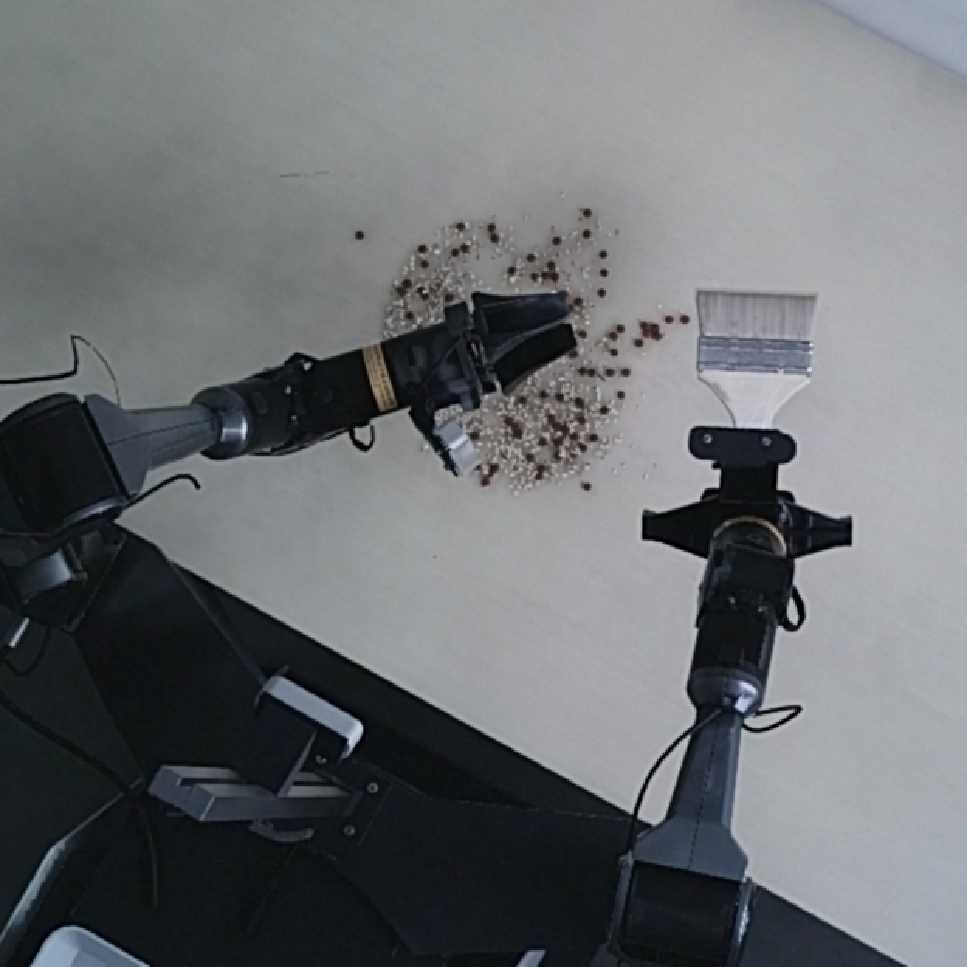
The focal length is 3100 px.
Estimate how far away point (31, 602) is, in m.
2.461
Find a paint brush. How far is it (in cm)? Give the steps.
Location: (761, 327)
Edge pixels: (697, 355), (811, 361)
Apparent size = √((811 - 697)² + (361 - 355)²) = 114 px
Physical size ≈ 9.3 cm
Distance from the camera = focal length · physical size / apparent size = 3100 · 9.3 / 114 = 252.9 cm
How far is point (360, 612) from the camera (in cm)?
265.5
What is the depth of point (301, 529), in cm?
266.9
